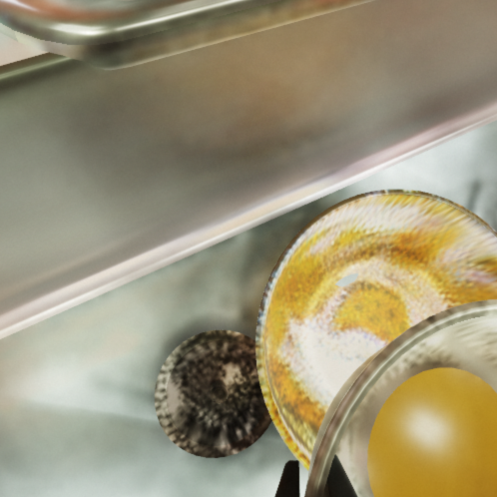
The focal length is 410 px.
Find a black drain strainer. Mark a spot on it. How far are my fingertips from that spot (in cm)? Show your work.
Where the fingertips would meet: at (310, 471), depth ≈ 11.2 cm
Black drain strainer: at (221, 363), depth ≈ 25.2 cm
Ahead = object depth − fingertip depth = 25.2 − 11.2 = 14.0 cm
Right of the fingertips ≈ -4.9 cm
Down from the fingertips ≈ 0.7 cm
Straight-line distance = √(ahead² + right² + down²) = √(14.0² + (-4.9)² + 0.7²) = 14.8 cm
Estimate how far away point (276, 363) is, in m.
0.242
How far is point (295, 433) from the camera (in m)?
0.221
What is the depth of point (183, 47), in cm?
8.4
